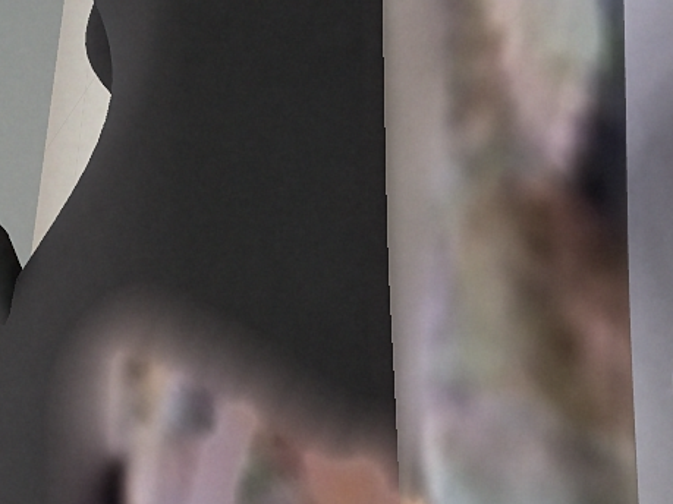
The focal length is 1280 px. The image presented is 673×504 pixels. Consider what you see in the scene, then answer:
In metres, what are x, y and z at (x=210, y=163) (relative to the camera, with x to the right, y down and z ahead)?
(-0.018, -0.013, 0.187)

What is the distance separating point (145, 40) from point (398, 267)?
0.052m

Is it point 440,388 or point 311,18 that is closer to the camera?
point 440,388

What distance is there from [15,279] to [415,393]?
0.209ft

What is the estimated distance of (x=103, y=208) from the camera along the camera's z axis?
0.187 metres

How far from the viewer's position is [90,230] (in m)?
0.187

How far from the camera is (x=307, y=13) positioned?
198 mm

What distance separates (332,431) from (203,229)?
0.034 meters

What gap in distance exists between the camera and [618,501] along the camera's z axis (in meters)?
0.168

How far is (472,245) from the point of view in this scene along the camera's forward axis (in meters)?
0.183

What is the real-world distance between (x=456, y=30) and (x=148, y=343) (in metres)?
0.066

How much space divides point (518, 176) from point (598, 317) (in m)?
0.023

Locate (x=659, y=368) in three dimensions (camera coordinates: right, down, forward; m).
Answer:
(0.070, 0.025, 0.283)

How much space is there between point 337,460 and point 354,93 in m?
0.056

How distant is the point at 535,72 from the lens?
18.8cm

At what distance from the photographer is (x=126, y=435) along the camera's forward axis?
0.176 metres

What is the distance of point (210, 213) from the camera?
0.185 m

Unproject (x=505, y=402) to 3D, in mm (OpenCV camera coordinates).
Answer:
(23, 20, 174)

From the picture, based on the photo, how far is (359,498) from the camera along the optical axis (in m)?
0.174
